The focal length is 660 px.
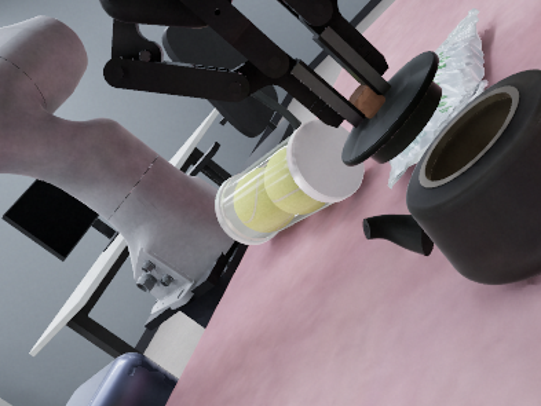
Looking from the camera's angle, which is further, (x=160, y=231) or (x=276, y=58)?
(x=160, y=231)

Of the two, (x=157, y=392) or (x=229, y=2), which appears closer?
(x=229, y=2)

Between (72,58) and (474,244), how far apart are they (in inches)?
27.33

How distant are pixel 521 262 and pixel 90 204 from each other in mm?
652

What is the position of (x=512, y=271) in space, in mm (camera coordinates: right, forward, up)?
(102, 276, -29)

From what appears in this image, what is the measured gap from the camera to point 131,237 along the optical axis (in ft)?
2.774

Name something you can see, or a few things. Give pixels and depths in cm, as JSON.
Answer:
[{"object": "small disk", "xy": [395, 128], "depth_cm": 26.0}, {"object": "clear tube", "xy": [299, 167], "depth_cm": 54.7}]

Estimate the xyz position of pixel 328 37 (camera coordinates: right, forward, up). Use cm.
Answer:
(2.3, 26.9, 6.7)

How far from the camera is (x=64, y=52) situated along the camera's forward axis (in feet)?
2.743

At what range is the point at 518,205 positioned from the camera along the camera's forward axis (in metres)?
0.262

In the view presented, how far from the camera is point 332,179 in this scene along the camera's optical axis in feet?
1.836

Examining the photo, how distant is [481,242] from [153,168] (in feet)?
1.978

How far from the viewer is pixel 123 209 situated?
2.685 feet

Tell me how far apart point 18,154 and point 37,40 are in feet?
0.497

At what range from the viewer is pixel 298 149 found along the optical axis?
1.810 feet

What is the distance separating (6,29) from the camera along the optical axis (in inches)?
32.69

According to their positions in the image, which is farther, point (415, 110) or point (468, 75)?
point (468, 75)

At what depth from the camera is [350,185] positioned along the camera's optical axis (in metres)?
0.567
